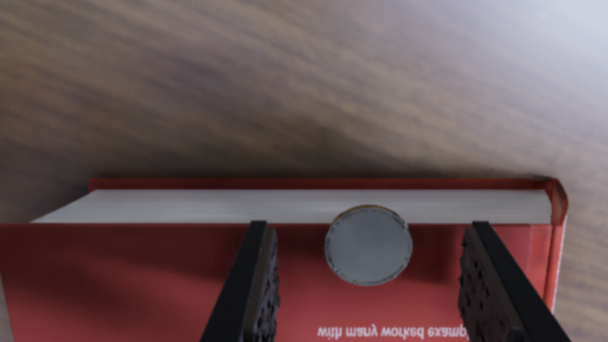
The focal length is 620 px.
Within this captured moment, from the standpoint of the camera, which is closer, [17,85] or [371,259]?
[371,259]

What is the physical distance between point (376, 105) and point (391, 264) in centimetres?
5.2

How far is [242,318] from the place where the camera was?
0.12 metres

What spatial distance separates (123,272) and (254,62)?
7.3cm

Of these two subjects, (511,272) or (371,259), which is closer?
(511,272)

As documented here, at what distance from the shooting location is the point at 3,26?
0.19 meters

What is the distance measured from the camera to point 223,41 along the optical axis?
0.19 m

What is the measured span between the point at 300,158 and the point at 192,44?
49 mm

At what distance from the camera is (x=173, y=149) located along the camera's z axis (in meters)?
0.20

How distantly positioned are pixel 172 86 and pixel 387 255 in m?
0.09

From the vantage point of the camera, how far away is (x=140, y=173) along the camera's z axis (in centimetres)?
20.7

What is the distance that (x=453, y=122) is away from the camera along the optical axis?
0.20m

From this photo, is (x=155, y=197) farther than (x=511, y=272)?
Yes

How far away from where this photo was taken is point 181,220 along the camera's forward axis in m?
0.18

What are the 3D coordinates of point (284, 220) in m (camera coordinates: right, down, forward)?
(-0.006, 0.014, 0.181)

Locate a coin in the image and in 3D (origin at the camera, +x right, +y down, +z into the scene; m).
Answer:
(383, 252), at (0.022, 0.022, 0.170)

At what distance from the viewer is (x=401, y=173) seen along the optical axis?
20.3 centimetres

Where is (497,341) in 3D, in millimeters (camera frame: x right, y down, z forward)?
(39, 35, 125)
